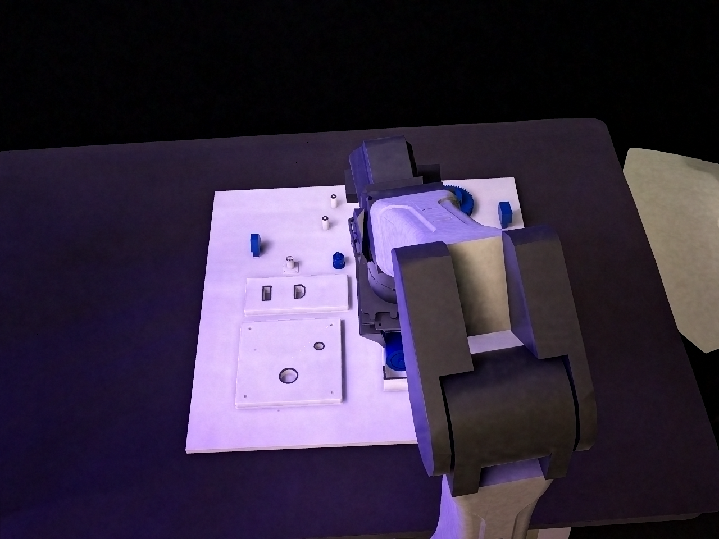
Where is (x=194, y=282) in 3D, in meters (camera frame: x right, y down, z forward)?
(-0.194, 0.016, 1.103)

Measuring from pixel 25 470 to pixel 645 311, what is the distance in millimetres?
682

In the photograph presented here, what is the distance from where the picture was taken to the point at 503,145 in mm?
1248

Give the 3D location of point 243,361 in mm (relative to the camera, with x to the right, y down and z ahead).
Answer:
(-124, 99, 1004)

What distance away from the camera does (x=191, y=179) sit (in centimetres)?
122.6

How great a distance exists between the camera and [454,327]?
0.494 meters

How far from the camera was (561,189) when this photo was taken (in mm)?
1187

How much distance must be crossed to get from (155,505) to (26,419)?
183 mm

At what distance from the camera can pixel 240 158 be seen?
49.27 inches

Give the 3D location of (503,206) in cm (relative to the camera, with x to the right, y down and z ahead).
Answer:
(17.3, -7.6, 112.3)

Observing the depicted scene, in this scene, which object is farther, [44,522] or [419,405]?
[44,522]

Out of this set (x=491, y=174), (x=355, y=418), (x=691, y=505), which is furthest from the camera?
(x=491, y=174)

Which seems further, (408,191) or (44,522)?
(44,522)

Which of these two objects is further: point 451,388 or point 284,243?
point 284,243

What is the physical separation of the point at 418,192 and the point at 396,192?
0.018 metres

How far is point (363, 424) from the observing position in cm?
95.4

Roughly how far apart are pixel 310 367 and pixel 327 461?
0.109 m

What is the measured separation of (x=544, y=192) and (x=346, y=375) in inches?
14.80

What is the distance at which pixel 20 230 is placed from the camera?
117.5 centimetres

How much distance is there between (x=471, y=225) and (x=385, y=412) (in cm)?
43.5

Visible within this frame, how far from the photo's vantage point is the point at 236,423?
3.152ft

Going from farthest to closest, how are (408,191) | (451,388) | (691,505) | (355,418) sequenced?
(355,418) → (691,505) → (408,191) → (451,388)

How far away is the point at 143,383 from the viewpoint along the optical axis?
100.8 cm
